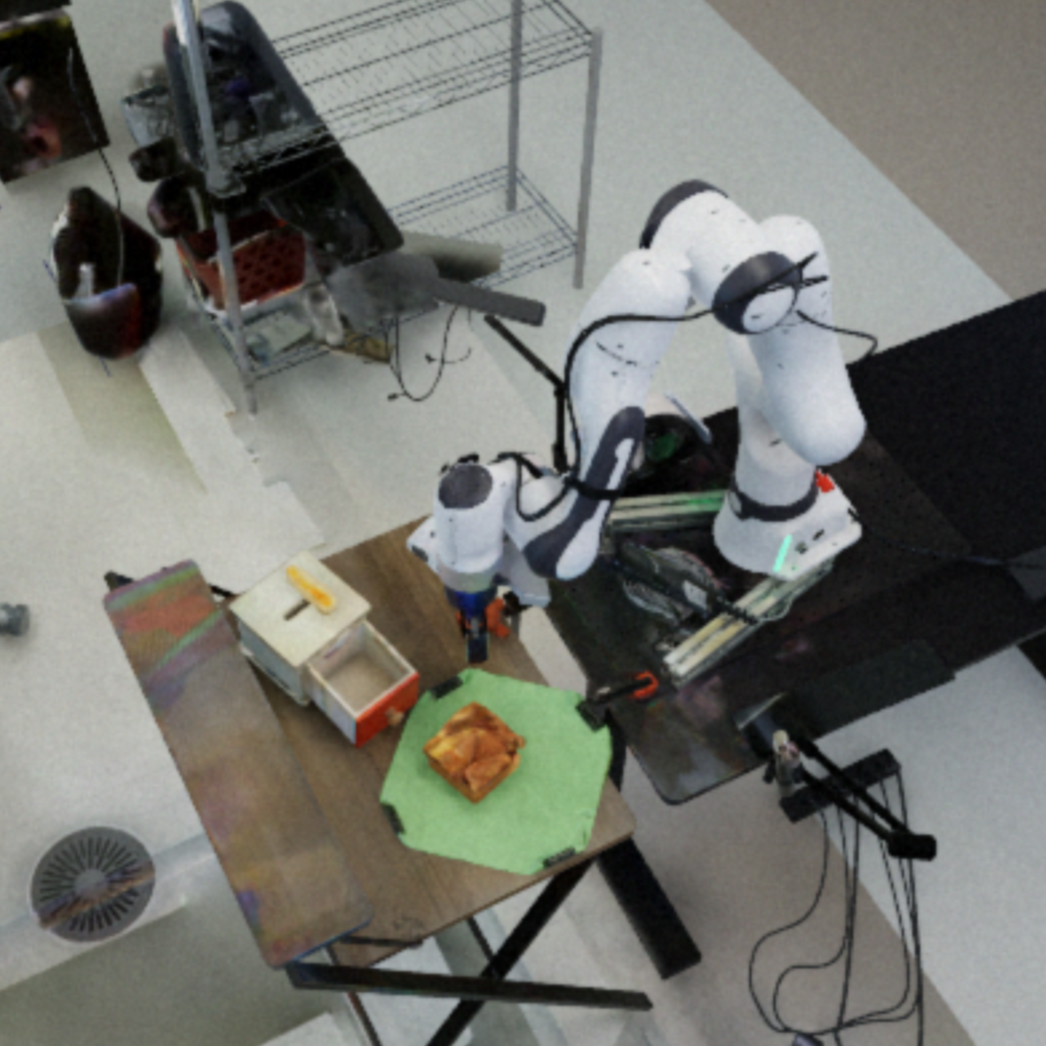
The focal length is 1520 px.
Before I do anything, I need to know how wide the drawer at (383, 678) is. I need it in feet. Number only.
0.5
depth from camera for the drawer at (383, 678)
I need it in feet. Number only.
7.4
